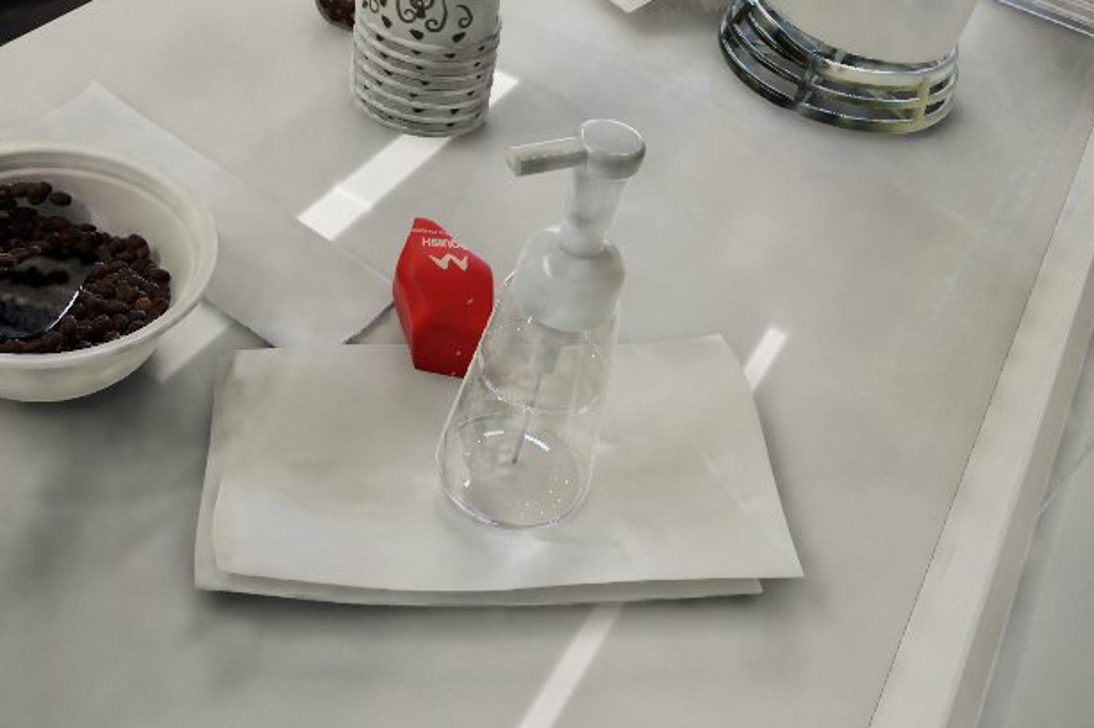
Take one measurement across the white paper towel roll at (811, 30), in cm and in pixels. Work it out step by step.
Actual size ≈ 15.6 cm
Opposite edges: (721, 21), (958, 45)
Size in the image = √((958 − 721)² + (45 − 21)²) = 238 px
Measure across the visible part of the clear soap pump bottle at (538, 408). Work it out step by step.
Actual size ≈ 6.1 cm
Opposite edges: (462, 380), (599, 431)
Size in the image = √((599 − 462)² + (431 − 380)²) = 146 px
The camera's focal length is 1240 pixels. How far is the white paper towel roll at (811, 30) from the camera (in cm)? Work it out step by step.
Depth = focal length × actual size / size in the image = 1240 × 15.6 / 238 = 81.3 cm
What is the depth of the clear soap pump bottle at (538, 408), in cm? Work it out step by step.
Depth = focal length × actual size / size in the image = 1240 × 6.1 / 146 = 51.8 cm
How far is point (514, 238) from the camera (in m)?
0.693
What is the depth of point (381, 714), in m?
0.470
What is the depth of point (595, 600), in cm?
51.9
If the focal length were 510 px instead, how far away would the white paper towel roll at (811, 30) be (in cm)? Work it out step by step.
Depth = focal length × actual size / size in the image = 510 × 15.6 / 238 = 33.4 cm
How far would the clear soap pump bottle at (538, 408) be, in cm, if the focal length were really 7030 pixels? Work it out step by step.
Depth = focal length × actual size / size in the image = 7030 × 6.1 / 146 = 293.7 cm
